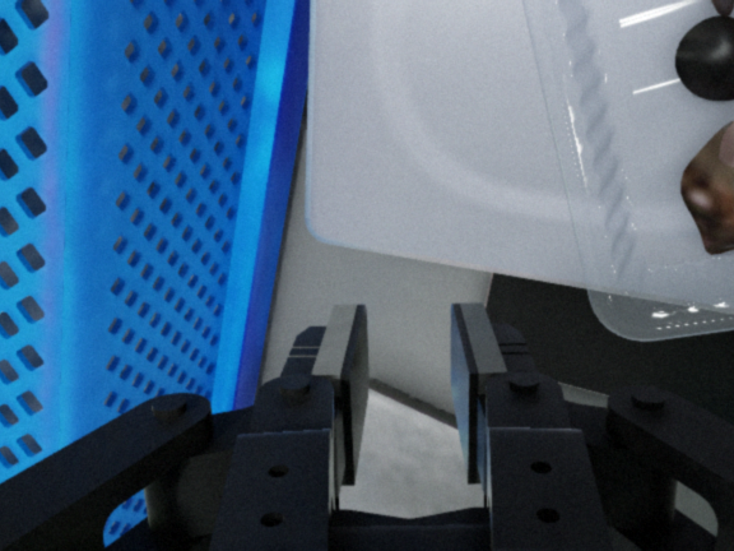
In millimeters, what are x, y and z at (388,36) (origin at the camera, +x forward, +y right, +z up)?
(279, 8, 92)

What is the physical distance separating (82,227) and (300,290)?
0.182m

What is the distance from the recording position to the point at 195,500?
11.2 centimetres

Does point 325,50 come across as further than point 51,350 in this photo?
No

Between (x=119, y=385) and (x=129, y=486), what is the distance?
0.925 feet

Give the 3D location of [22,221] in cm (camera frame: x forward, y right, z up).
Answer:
(29.5, -13.5, 2.1)

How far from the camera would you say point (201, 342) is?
43.2 centimetres

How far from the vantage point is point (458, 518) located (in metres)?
0.088

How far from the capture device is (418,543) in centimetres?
8.3

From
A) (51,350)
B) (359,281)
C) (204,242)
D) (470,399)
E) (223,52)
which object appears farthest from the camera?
(359,281)

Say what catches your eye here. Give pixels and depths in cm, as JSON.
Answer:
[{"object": "upturned blue crate", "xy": [79, 301], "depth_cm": 31.4}]

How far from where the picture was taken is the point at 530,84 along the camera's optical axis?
0.885 ft

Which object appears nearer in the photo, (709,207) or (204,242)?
(709,207)

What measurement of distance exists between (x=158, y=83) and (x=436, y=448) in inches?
9.78

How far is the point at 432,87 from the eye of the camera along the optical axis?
28.2 centimetres

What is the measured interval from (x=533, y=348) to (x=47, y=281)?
257 mm

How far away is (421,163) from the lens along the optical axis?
293 millimetres

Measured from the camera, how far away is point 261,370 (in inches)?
19.57
